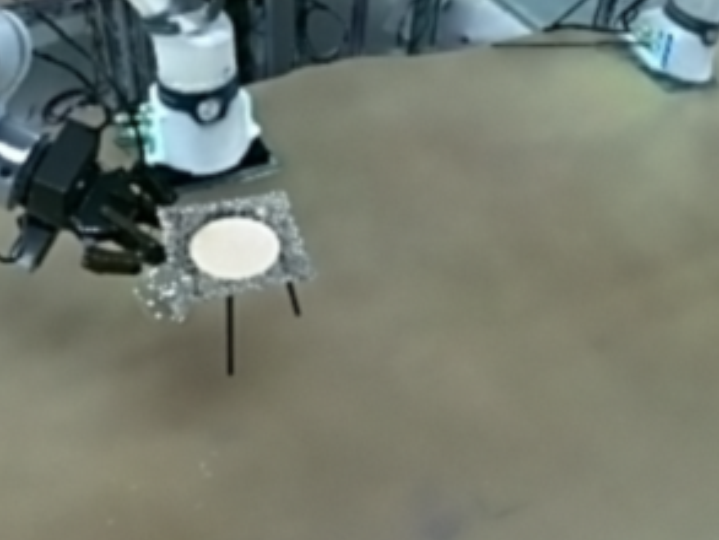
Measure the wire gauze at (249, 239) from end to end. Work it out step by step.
Real size ≈ 12.5 cm
Opposite edges: (166, 257), (299, 230)
Size in the image = √((299 − 166)² + (257 − 230)²) = 136 px
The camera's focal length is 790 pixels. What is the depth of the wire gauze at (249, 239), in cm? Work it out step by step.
Distance from the camera = focal length × real size ÷ size in the image = 790 × 12.5 ÷ 136 = 72.6 cm
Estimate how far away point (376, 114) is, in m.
1.264
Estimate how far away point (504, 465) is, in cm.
87.1
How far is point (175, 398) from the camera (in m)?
0.926
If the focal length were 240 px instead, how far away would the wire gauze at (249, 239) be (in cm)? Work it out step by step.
Distance from the camera = focal length × real size ÷ size in the image = 240 × 12.5 ÷ 136 = 22.1 cm
